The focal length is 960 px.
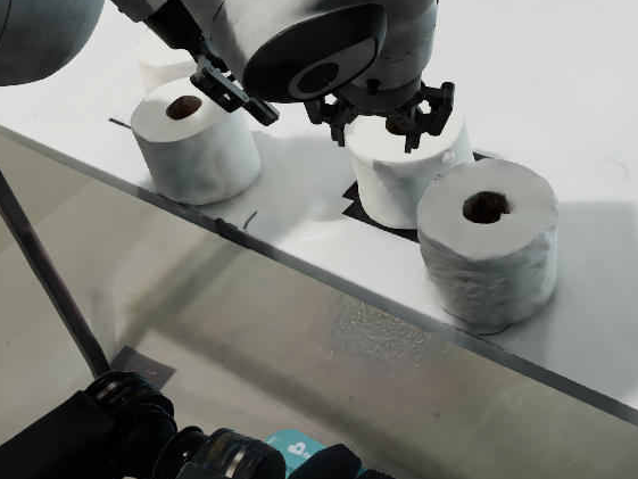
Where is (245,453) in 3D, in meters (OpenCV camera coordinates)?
(-0.086, 0.249, 1.125)

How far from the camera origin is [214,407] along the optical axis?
6.084ft

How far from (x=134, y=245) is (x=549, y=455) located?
106.1 cm

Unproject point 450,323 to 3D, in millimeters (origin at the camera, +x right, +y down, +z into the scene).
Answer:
(129, 82, 944)

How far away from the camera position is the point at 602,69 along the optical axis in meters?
1.183

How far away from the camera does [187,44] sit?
93.9 cm

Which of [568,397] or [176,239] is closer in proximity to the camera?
[568,397]

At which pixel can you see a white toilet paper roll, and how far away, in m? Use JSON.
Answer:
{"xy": [180, 121], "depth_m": 1.087}

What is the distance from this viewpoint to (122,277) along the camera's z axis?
215.8 cm

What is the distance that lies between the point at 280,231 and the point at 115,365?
39.62 inches

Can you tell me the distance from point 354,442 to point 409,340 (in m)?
0.247

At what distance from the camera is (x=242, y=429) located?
5.930 feet

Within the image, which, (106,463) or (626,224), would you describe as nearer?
(626,224)

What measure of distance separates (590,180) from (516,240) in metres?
0.229

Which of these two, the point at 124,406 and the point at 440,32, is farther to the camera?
the point at 440,32

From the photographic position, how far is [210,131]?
3.513 feet

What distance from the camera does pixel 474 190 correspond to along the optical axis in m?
0.921

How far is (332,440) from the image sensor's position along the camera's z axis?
175.6cm
